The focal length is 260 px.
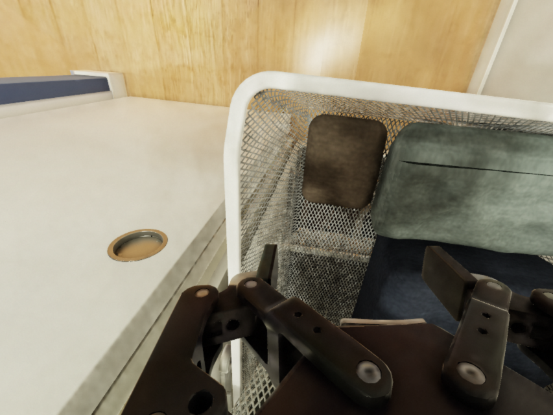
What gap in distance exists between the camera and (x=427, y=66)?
3.053 feet

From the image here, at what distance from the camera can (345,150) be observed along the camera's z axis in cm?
28.2

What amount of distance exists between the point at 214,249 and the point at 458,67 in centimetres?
108.3

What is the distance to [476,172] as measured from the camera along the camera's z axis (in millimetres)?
237

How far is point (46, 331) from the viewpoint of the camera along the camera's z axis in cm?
22.8

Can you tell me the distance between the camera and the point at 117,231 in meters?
0.348

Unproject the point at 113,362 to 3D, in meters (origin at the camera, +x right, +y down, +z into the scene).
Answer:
(-0.129, 0.124, 0.223)

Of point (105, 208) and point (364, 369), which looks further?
point (105, 208)

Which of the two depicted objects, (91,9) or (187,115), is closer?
(187,115)

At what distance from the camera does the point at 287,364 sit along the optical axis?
0.093 m

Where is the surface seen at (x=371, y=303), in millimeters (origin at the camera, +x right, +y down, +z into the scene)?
(122, 121, 323)

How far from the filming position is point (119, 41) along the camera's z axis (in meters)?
1.116

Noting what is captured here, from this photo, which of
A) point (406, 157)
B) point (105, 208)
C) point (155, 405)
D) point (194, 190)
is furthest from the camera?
point (194, 190)

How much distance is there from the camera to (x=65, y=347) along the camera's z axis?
21.6 centimetres

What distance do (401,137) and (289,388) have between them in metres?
0.249

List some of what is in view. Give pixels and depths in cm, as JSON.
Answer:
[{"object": "folded grey green cloth", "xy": [458, 205], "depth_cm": 25.6}, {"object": "brown folded cloth", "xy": [354, 167], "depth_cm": 28.9}, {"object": "mesh drawer", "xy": [439, 99], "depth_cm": 16.9}]

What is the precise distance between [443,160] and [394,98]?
10.4cm

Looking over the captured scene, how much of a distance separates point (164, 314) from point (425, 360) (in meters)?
0.287
